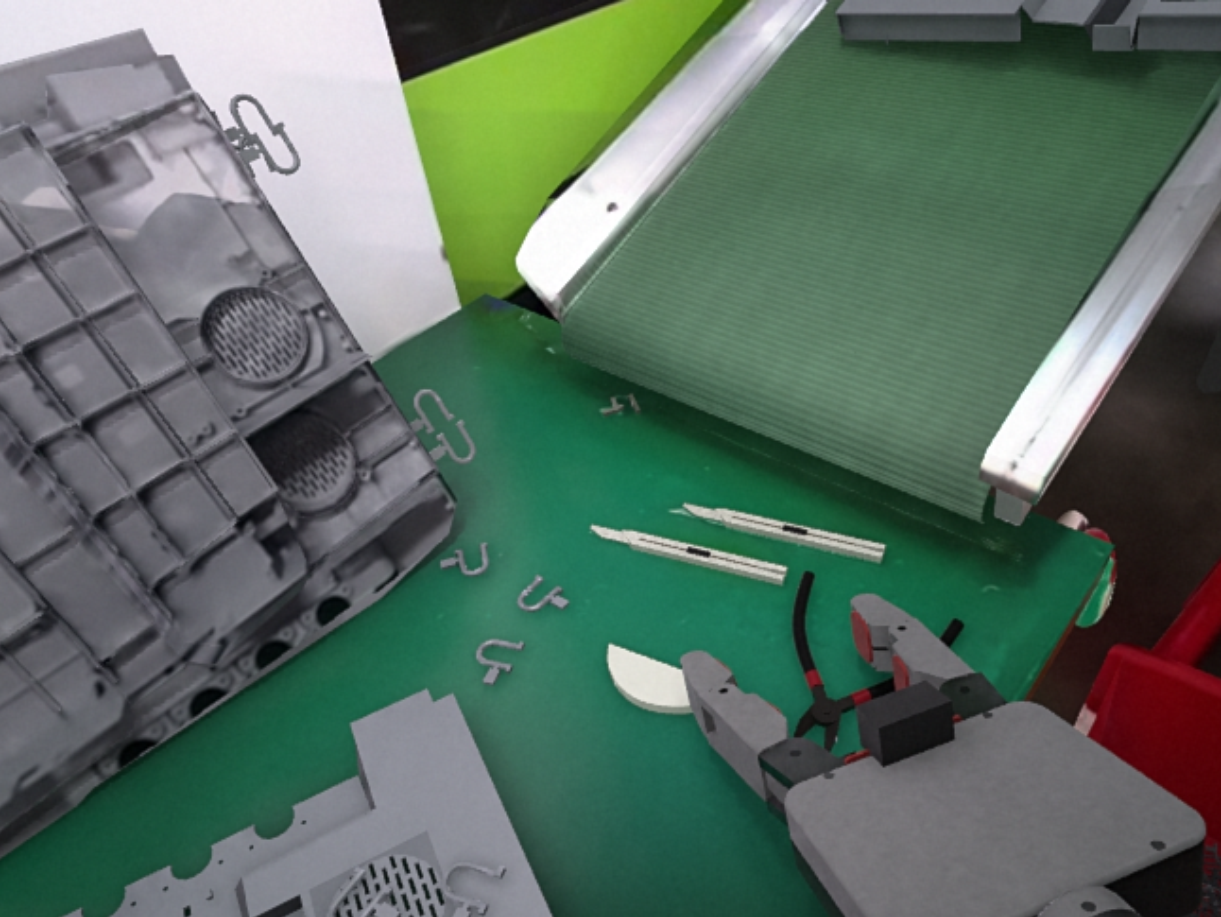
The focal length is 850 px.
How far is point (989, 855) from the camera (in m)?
0.349
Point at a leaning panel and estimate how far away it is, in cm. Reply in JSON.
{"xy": [103, 101], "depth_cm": 56.0}
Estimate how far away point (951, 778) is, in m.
0.396
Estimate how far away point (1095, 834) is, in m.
0.348
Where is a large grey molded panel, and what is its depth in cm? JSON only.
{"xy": [44, 462], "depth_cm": 51.7}
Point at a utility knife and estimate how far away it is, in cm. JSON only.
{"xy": [772, 571], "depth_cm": 66.9}
